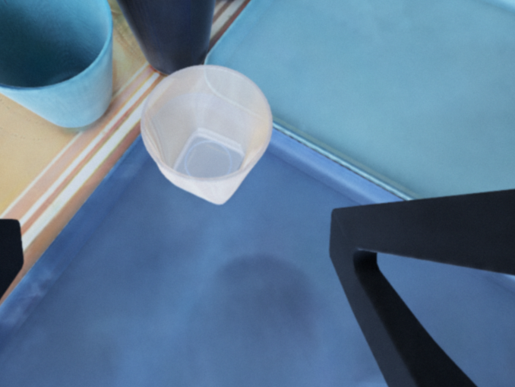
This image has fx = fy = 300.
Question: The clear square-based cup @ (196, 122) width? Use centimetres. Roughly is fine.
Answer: 7

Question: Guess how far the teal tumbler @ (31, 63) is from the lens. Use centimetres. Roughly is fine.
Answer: 22

